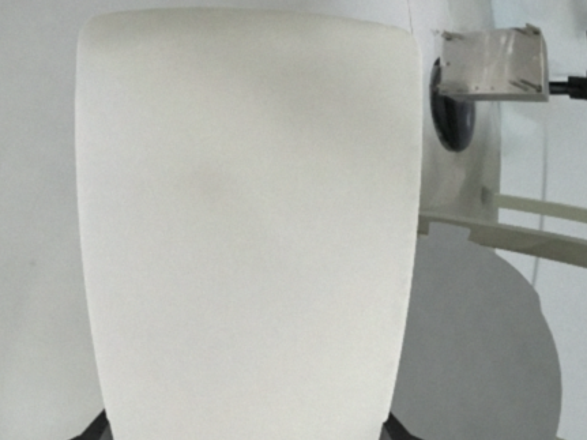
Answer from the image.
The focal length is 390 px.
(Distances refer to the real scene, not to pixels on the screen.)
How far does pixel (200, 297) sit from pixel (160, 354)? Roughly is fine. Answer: around 0.02 metres
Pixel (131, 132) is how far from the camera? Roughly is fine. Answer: around 0.09 metres
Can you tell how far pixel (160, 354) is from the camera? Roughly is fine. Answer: around 0.10 metres
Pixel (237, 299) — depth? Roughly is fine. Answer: around 0.10 metres
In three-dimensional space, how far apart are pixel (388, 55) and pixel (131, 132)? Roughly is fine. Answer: around 0.07 metres
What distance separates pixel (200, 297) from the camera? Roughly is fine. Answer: around 0.10 metres
